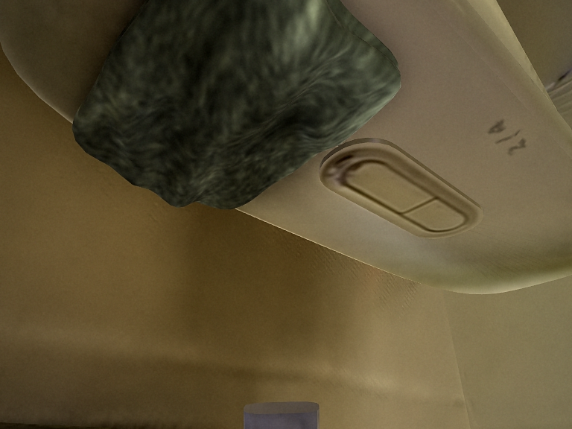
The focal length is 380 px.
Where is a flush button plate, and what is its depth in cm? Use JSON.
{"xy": [399, 162], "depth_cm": 18.9}
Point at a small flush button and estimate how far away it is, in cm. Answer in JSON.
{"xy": [430, 211], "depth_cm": 22.6}
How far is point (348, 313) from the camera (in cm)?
45.6
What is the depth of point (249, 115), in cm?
13.5
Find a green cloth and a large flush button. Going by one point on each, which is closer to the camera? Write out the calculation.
Green cloth: at (220, 62), depth ≈ 12.8 cm
Large flush button: at (374, 182), depth ≈ 20.4 cm
Comparison: 12.8 < 20.4
Answer: green cloth
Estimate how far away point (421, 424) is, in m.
0.464
